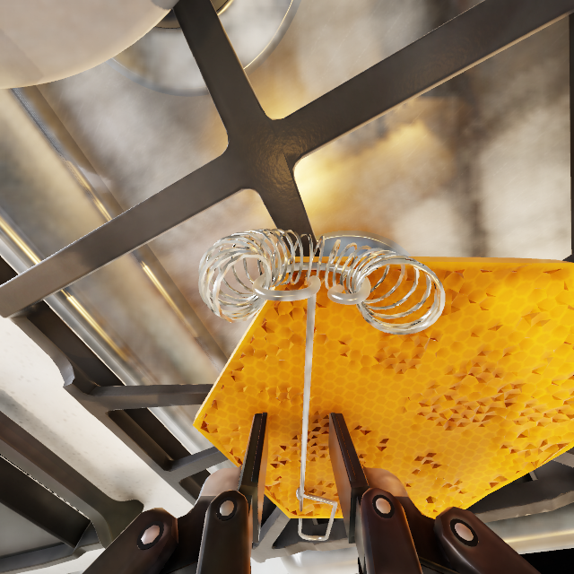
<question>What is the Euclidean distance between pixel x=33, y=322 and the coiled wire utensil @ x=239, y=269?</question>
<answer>Approx. 0.136 m</answer>
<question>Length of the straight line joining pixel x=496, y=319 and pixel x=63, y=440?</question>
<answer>Approx. 0.327 m</answer>
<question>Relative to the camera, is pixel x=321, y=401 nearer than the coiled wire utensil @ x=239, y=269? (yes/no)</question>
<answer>No</answer>
